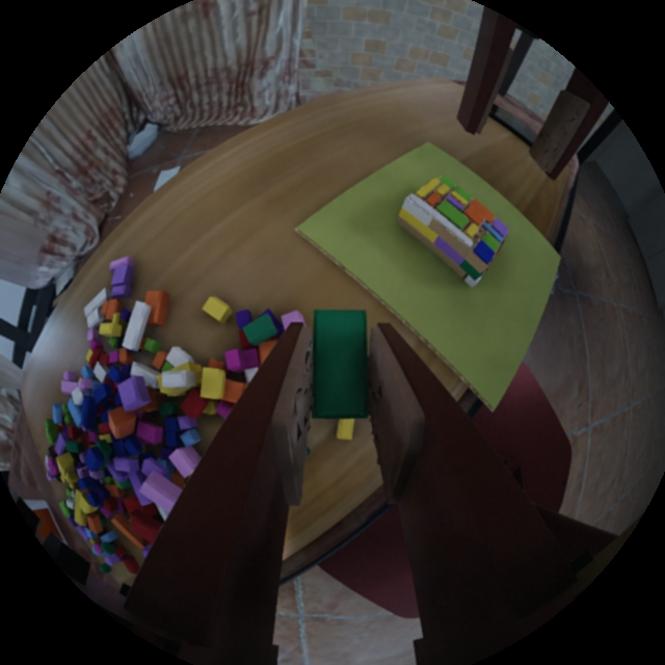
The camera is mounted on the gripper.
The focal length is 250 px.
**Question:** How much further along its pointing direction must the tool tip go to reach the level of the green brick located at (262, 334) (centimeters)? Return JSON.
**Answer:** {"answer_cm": 5.9}

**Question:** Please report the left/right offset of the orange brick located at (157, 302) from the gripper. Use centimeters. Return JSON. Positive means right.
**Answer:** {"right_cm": -12.3}

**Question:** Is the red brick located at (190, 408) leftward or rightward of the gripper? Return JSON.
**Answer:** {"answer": "left"}

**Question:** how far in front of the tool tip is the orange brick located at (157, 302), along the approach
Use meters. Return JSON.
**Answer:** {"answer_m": 0.077}

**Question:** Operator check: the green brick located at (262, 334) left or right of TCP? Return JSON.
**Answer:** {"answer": "left"}

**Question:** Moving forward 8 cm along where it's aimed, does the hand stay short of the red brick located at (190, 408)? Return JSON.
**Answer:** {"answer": false}

